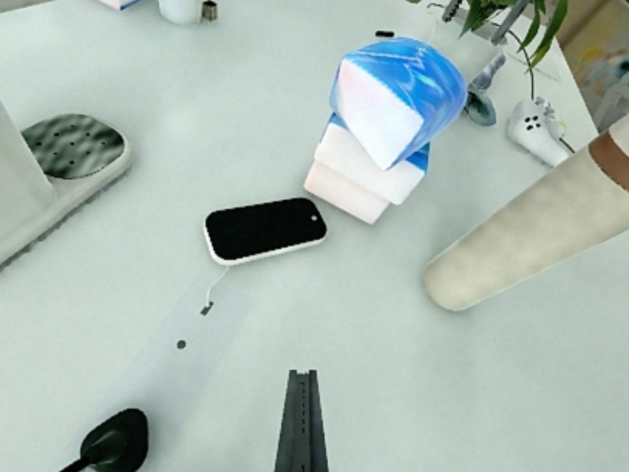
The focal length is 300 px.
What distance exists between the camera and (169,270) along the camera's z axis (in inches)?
10.53

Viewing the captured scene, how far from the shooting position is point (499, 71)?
848 millimetres

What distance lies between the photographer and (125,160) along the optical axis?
0.30 m

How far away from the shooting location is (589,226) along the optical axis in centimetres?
21.3

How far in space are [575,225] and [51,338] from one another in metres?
0.38

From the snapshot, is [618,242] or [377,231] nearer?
[377,231]

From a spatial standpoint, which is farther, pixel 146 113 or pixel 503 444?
pixel 146 113

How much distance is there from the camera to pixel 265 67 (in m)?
0.50

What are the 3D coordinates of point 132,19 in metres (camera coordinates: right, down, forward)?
(-0.286, -0.338, 0.455)

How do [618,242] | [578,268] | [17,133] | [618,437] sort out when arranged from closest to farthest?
[17,133] → [618,437] → [578,268] → [618,242]

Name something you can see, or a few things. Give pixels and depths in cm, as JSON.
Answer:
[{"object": "black plug", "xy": [107, 444], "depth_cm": 16.2}, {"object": "teal oval shell", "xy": [475, 107], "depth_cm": 61.3}, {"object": "white game controller", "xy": [527, 115], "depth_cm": 60.8}, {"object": "tissue pack", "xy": [396, 93], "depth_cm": 23.3}, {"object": "cream water cup", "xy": [572, 200], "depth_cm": 21.2}, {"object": "black rounded slab", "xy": [285, 228], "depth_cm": 31.5}]

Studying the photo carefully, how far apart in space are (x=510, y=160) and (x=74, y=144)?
678 millimetres

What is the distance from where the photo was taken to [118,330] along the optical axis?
0.755 ft

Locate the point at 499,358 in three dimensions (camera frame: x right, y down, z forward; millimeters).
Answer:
(197, 130, 330)

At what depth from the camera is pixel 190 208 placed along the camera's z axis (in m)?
0.31

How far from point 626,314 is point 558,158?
0.31 metres

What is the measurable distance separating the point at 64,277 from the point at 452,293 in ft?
1.17

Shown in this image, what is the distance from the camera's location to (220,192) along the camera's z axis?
1.085ft
